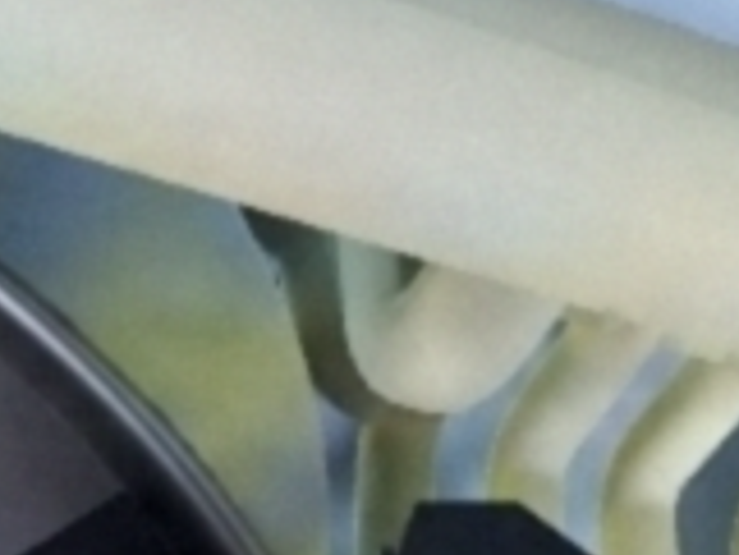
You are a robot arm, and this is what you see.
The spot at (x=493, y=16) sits three inches from the camera.
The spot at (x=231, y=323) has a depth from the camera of four inches.
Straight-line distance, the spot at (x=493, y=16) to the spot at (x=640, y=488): three inches.
